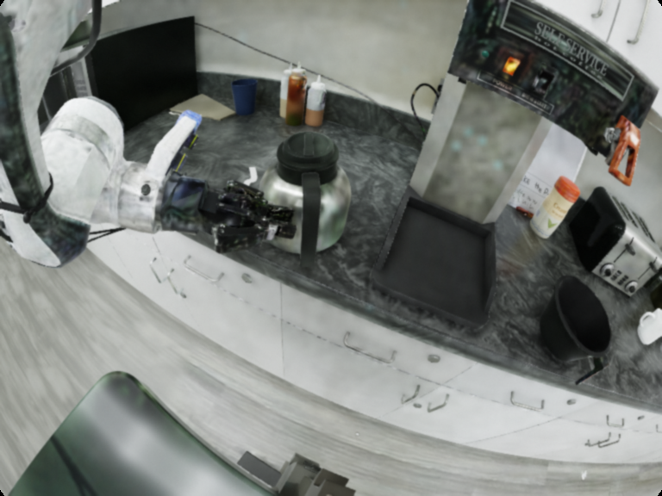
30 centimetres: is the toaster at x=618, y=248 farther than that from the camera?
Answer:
Yep.
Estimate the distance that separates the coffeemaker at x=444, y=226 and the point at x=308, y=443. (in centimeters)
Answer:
About 99 centimetres.
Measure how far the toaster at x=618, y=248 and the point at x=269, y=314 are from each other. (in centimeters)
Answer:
About 93 centimetres.
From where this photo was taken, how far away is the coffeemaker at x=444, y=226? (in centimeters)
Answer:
About 56 centimetres.
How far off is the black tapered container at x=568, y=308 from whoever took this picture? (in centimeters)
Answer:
About 44 centimetres.
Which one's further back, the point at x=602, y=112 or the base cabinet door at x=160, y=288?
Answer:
The base cabinet door at x=160, y=288.
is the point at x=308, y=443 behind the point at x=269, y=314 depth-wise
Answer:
Yep.
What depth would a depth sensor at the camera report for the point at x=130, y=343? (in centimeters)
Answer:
About 109 centimetres.
